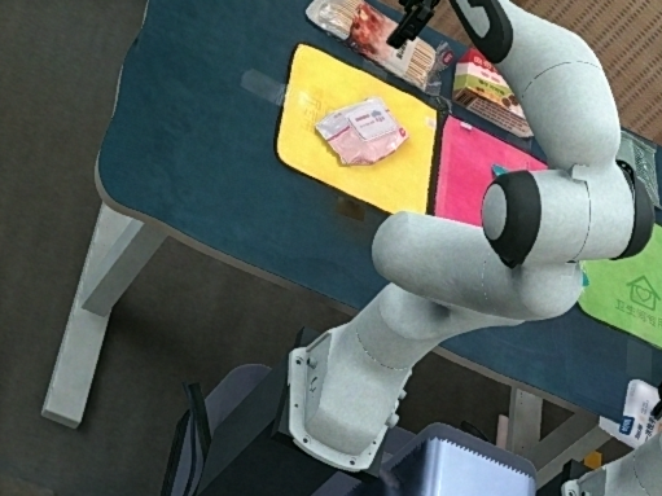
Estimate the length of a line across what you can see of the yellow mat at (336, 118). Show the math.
True size: about 36.5 cm
Edge pixels: (239, 74), (431, 161)
Size in pixels = sqrt((431 - 239)^2 + (161 - 74)^2) = 211 px
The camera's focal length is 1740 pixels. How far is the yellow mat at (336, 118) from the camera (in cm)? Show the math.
Depth = focal length * true size / size in pixels = 1740 * 36.5 / 211 = 301.0 cm
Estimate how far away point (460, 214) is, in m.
3.00
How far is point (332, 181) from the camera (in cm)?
286.1
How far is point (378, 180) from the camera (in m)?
2.92
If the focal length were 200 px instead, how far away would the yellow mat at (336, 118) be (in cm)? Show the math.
Depth = focal length * true size / size in pixels = 200 * 36.5 / 211 = 34.6 cm
